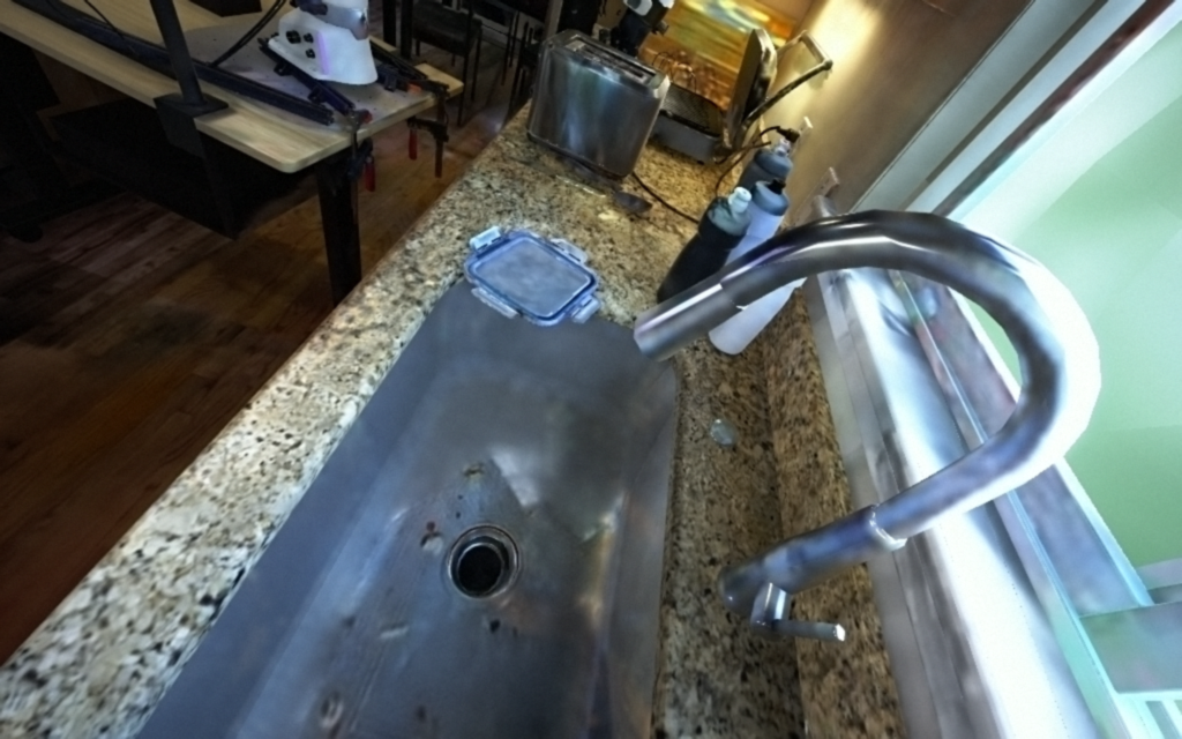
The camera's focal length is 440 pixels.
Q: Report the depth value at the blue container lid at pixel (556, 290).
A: 69.9 cm.
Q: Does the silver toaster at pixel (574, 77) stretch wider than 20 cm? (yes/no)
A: Yes.
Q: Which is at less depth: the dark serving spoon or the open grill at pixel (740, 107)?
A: The dark serving spoon.
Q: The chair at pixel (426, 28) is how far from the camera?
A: 247.0 cm.
